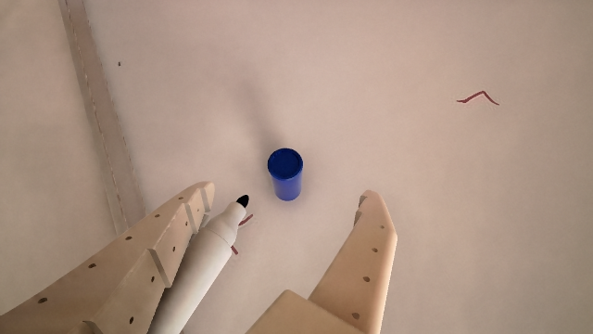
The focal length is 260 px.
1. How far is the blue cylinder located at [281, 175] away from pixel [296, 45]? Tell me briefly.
122 mm
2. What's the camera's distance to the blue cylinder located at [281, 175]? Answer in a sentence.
The camera is 117 mm from the blue cylinder located at [281, 175].
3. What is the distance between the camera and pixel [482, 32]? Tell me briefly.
Approximately 199 mm.
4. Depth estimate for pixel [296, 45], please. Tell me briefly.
Looks like 194 mm.
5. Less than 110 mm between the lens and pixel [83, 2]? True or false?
false
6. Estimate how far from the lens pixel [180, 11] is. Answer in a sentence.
It's 207 mm away.
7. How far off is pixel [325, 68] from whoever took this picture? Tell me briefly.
Looks like 186 mm.
